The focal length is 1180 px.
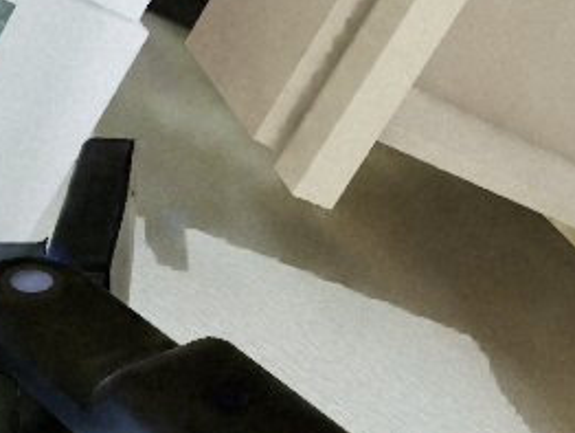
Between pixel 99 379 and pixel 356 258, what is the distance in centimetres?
67.2

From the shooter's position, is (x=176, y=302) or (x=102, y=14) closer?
(x=102, y=14)

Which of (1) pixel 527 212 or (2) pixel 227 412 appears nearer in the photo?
(2) pixel 227 412

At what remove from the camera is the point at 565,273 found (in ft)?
3.492

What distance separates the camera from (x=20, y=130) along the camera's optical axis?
439mm

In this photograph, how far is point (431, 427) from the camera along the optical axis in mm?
600

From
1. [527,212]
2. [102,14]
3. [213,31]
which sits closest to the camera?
[102,14]

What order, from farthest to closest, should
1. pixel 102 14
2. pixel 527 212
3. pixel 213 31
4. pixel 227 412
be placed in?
pixel 527 212, pixel 213 31, pixel 102 14, pixel 227 412

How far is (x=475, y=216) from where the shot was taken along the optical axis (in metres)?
1.058

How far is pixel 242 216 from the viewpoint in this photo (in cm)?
69.8

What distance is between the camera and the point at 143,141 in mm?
704

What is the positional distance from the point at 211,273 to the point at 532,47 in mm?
193

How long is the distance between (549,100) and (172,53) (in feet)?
1.357

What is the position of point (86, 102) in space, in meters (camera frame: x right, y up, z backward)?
(-0.076, 0.043, -0.442)

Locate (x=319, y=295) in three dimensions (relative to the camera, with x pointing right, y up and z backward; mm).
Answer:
(18, -44, -664)

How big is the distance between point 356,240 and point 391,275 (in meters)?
0.037

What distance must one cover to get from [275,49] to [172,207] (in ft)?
0.639

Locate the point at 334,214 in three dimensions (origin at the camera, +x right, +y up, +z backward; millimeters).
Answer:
(33, 2, -825)

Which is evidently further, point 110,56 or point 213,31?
point 213,31

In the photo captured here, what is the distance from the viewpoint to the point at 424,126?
1.584ft

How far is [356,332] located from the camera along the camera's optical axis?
65.0cm

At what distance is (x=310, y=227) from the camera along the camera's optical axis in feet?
2.504

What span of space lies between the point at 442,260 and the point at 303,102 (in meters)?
0.450
